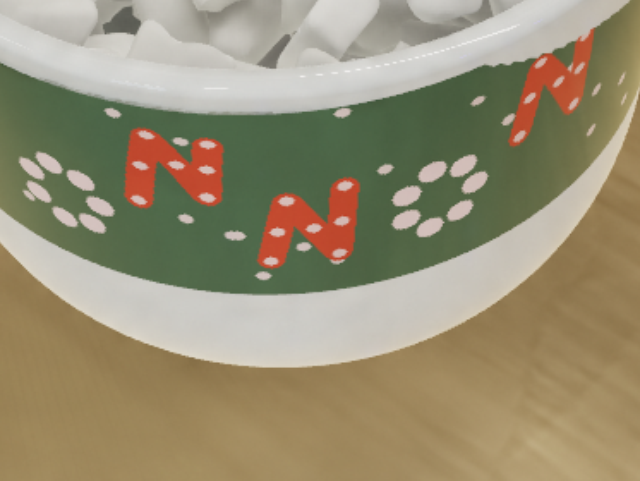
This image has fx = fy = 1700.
The estimated depth of the white marshmallows at (436,4) from the camera is 23.4 cm.
The surface at (385,474) has a depth from the camera of 31.5 cm.
The distance between the lens and the surface at (110,418) is 32.4 cm.
